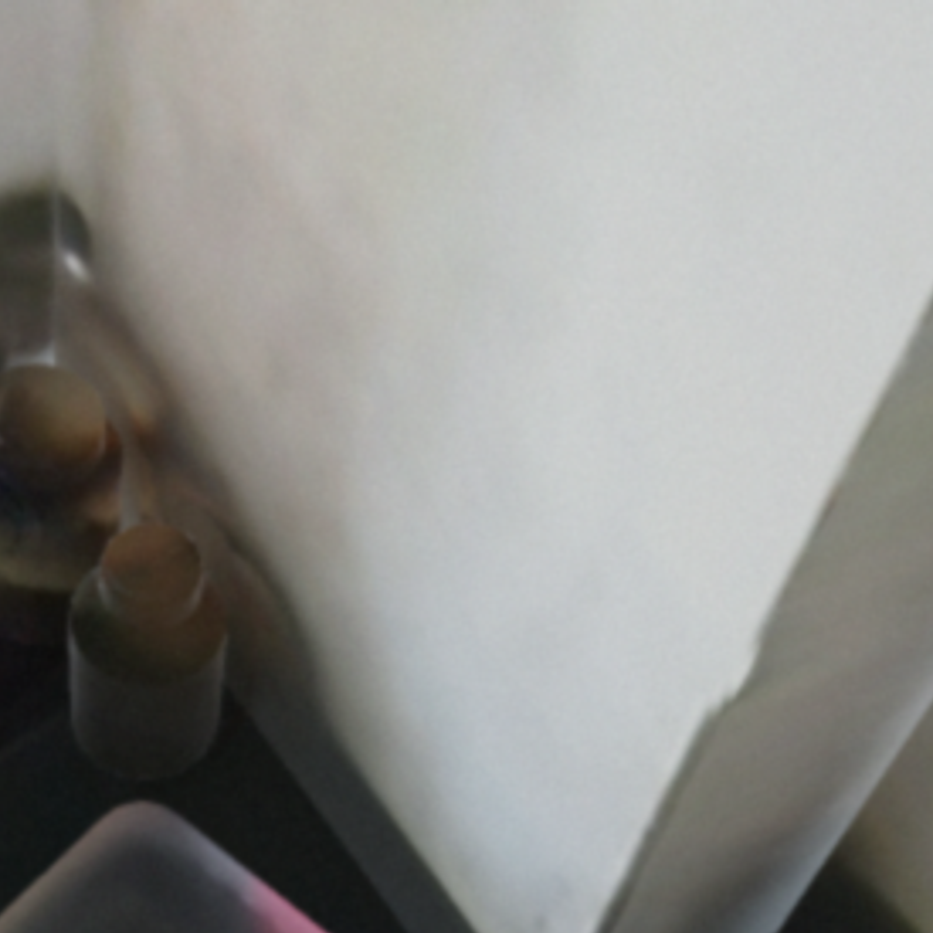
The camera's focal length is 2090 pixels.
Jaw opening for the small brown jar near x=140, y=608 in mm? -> Around 61 millimeters.
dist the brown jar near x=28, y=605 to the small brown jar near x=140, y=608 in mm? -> Around 106 millimeters.
